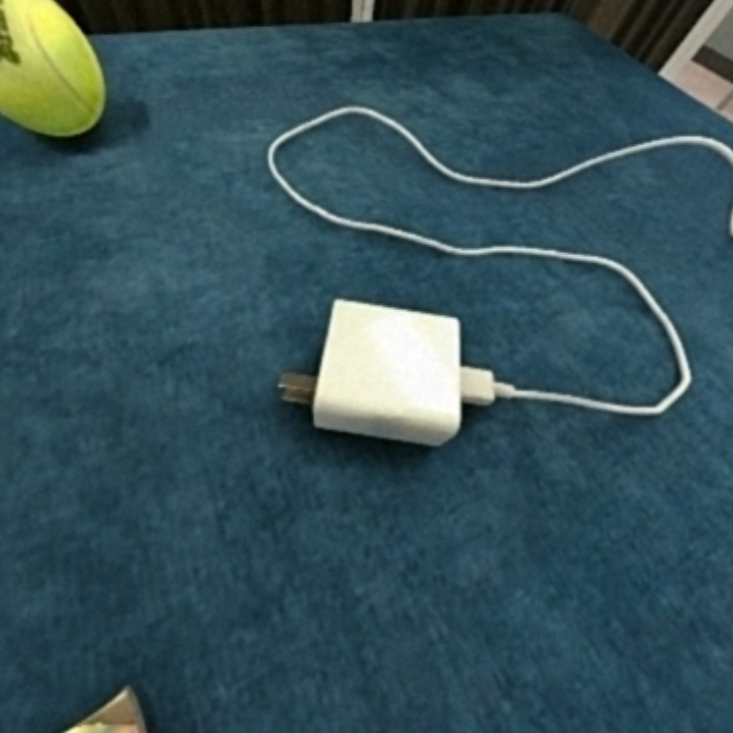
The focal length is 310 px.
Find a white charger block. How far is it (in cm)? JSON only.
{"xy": [389, 398], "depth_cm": 10.7}
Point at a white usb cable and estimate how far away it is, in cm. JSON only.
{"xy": [660, 406], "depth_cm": 13.2}
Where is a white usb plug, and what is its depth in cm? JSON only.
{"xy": [479, 383], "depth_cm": 12.3}
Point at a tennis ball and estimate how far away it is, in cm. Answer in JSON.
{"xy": [29, 43], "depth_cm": 15.1}
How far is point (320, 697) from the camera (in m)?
0.093
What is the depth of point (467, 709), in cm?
9.4
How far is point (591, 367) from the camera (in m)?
0.152
